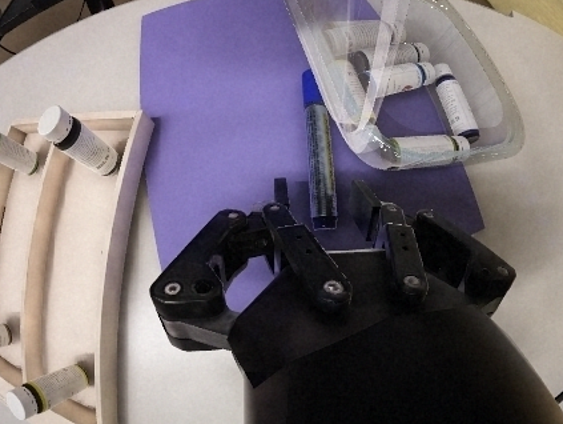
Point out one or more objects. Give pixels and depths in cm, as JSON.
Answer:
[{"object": "marker", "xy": [322, 164], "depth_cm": 18.2}, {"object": "white bottle", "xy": [79, 147], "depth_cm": 14.3}]

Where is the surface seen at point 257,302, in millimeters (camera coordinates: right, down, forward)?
(-7, 26, 78)

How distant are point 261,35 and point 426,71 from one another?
15.6 centimetres

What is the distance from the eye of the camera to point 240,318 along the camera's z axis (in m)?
0.07

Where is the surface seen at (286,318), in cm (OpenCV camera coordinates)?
(0.2, 2.9, 7.3)

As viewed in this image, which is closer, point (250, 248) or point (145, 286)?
point (250, 248)

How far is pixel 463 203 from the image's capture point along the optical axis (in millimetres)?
199

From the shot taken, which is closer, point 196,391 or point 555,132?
point 196,391

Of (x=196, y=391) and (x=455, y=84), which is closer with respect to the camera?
(x=196, y=391)

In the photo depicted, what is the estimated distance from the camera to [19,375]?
14.4cm

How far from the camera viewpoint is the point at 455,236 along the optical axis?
105 millimetres

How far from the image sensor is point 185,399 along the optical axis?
0.16m

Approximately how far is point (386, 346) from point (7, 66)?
0.54 m

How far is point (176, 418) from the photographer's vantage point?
159mm

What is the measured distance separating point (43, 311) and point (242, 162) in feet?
0.72

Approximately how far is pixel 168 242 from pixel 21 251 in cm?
16.4

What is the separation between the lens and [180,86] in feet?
0.70

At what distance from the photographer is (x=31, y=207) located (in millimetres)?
186
